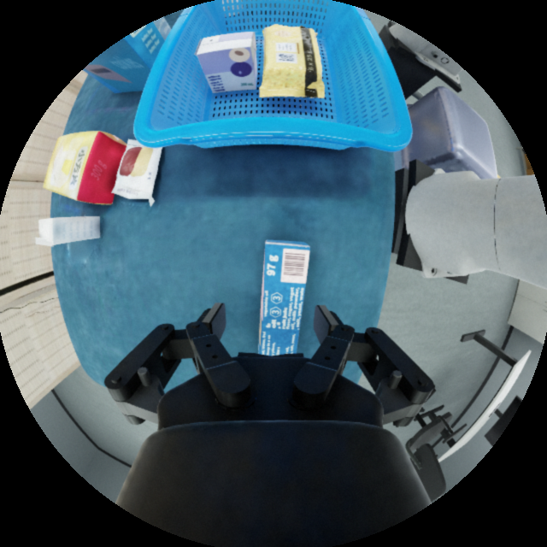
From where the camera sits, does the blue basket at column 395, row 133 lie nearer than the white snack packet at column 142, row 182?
yes
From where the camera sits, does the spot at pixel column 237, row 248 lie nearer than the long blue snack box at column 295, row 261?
no
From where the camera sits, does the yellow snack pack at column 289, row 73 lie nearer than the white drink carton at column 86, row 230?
yes
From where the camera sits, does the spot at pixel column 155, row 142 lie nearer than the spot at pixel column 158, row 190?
yes
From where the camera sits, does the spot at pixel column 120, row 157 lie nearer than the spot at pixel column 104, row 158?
no
